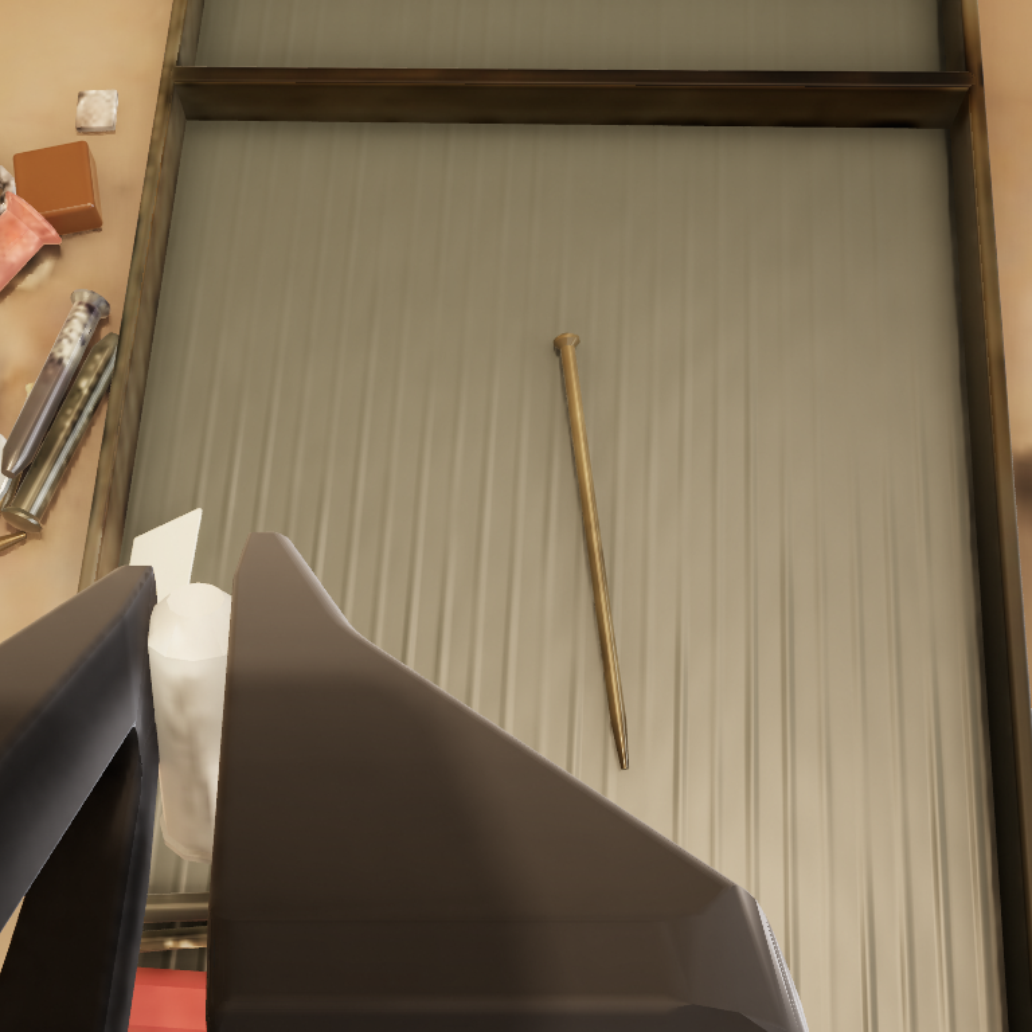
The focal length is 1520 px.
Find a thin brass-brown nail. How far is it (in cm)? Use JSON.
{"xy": [621, 731], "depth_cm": 24.5}
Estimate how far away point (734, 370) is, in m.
0.269
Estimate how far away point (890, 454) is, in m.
0.260
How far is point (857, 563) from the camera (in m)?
0.254
